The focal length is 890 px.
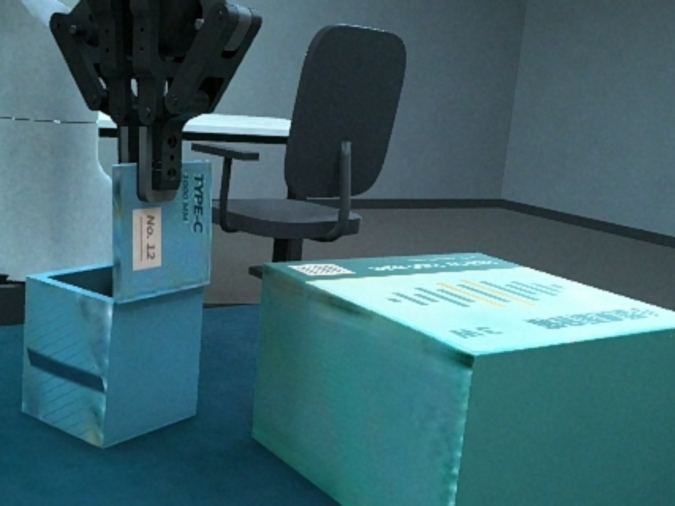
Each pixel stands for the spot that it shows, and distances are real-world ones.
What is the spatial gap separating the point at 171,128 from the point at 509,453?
22.3 cm

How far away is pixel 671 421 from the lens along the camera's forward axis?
0.44 meters

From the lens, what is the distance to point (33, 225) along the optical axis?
0.78 m

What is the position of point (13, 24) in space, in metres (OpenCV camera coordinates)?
(-0.274, -0.193, 0.745)

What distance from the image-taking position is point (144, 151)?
0.44m

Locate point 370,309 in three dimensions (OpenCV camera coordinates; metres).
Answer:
(0.015, 0.025, 0.402)

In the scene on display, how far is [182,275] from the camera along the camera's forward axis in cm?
48.1

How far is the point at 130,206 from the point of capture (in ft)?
1.45

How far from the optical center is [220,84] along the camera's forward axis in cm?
43.1

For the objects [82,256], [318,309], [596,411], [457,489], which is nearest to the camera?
[457,489]

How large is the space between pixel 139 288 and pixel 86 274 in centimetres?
7.0

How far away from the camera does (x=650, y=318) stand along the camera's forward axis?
1.439 ft

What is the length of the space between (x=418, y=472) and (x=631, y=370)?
113 millimetres

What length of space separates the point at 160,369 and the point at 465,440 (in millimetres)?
198

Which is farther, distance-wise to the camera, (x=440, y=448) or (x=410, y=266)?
(x=410, y=266)

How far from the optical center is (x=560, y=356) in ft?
1.25

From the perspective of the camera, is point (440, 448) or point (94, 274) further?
point (94, 274)
